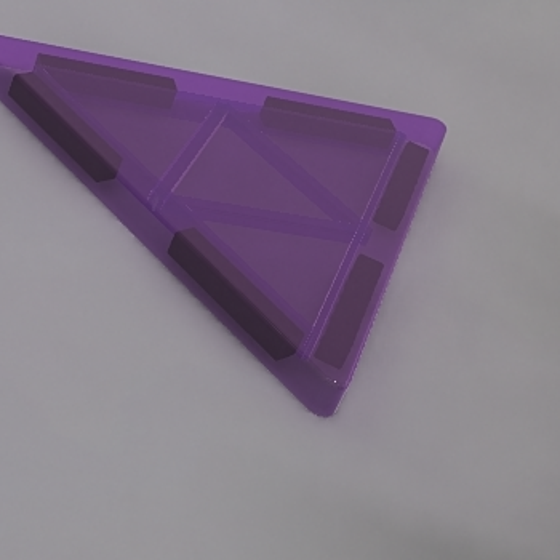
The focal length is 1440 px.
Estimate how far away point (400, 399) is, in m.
0.16
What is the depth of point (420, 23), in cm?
25.2
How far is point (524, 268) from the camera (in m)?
0.20
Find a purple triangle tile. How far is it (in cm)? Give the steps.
Location: (255, 218)
Endpoints: (37, 137), (391, 272)
Size in the image = √((391 - 37)² + (272 - 137)²) = 379 px
Physical size ≈ 4.7 cm
Depth = focal length · physical size / size in the image = 1440 · 4.7 / 379 = 17.9 cm
